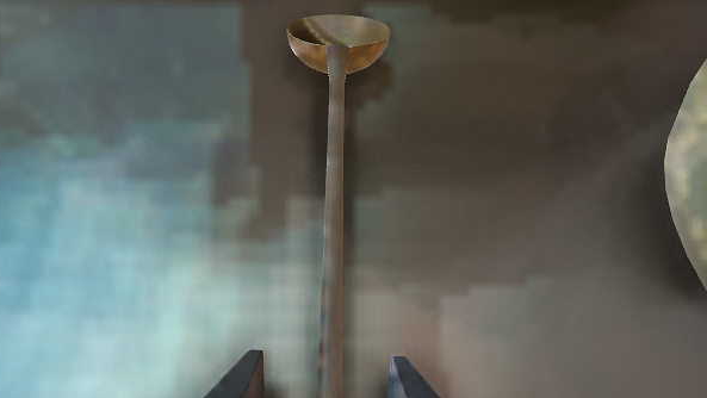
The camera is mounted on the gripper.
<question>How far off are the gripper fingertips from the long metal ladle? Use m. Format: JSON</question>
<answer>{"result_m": 0.100}</answer>
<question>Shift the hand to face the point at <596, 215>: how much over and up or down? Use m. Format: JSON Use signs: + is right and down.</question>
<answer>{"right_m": 0.077, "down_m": -0.016}</answer>
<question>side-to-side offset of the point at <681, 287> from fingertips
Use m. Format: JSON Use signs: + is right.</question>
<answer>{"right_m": 0.092}</answer>
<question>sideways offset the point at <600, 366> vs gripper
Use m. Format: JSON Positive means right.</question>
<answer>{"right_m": 0.064}</answer>
